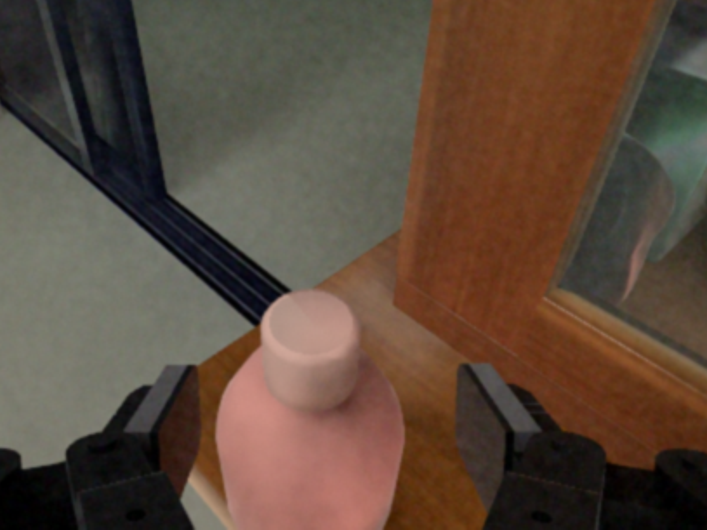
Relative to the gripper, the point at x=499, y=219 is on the right.
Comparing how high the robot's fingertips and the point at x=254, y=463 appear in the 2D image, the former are higher.
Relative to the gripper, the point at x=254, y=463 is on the left.
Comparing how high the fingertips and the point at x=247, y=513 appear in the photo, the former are higher.
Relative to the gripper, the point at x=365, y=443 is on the right.
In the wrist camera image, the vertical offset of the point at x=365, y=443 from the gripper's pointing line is 4 cm down.
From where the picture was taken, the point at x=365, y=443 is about 22 cm away.
